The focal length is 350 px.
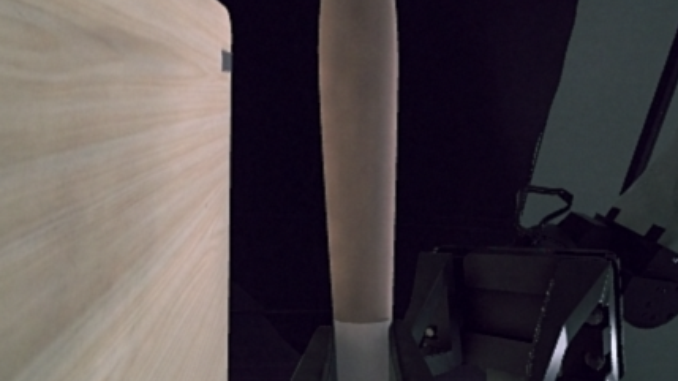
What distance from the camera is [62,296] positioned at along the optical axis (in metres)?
0.17

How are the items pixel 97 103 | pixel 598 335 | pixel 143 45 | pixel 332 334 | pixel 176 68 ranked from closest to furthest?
pixel 332 334 < pixel 598 335 < pixel 97 103 < pixel 143 45 < pixel 176 68

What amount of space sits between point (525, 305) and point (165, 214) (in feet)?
0.83

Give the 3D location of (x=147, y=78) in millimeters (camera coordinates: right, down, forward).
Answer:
(-117, -69, 235)

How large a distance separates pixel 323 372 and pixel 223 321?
47.5cm

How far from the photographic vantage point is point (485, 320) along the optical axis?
199 millimetres

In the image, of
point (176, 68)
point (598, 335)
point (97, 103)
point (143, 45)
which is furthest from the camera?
point (176, 68)

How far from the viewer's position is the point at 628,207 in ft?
0.86

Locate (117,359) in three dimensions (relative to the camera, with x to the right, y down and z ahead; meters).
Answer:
(-0.131, 0.102, 0.221)

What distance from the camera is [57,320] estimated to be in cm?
16.7

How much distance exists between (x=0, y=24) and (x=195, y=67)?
0.19 meters

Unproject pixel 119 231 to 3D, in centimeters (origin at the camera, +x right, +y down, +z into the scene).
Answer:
(-12.4, 2.4, 21.3)

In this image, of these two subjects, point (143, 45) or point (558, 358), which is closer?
point (558, 358)

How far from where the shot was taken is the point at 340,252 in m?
0.09

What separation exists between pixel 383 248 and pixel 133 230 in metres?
0.20

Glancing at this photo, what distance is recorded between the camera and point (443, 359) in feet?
0.59

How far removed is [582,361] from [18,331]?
23.9cm

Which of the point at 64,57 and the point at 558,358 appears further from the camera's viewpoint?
the point at 64,57

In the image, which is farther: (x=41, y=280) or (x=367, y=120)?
(x=41, y=280)

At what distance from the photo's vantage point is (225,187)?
1.481 feet

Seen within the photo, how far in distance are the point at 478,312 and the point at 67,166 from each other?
0.724 feet

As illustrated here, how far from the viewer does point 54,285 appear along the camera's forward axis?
16.4 cm

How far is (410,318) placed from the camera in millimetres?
165
